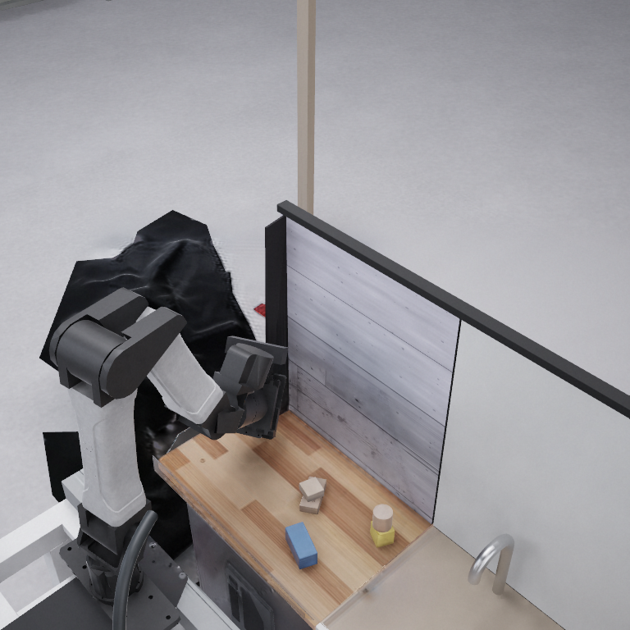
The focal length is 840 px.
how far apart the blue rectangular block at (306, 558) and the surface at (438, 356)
13.9 inches
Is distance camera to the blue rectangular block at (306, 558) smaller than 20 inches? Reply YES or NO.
NO
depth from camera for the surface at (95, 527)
41.2 inches
